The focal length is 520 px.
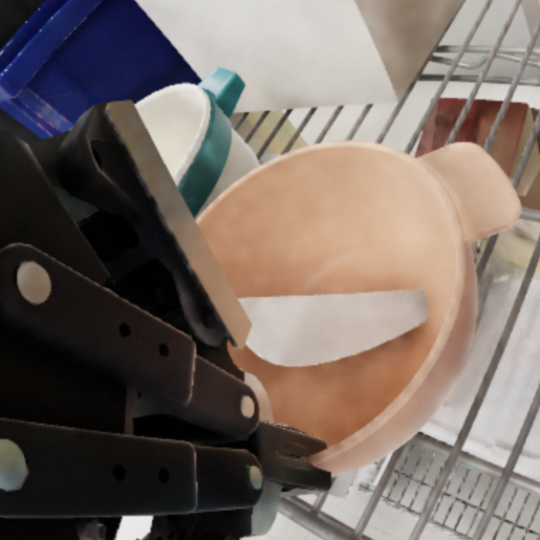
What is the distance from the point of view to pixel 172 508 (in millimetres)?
73

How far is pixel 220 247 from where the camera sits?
0.216 metres

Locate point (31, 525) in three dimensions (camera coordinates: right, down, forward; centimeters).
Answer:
(-3.3, 3.2, 5.8)

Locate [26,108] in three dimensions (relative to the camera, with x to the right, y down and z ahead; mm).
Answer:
(-175, -119, 334)

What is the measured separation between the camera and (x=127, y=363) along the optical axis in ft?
0.252

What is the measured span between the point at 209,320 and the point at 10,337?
0.052 meters

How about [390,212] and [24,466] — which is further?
[390,212]

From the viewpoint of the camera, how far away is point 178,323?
0.111 m

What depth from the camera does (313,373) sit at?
20.2cm

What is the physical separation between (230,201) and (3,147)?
0.442ft

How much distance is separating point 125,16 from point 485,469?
0.338 metres

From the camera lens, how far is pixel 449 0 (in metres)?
0.280

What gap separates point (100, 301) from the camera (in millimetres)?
76

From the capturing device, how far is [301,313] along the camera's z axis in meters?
0.183

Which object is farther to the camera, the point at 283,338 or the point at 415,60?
the point at 415,60

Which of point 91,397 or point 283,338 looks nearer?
point 91,397

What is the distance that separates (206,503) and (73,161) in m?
0.066
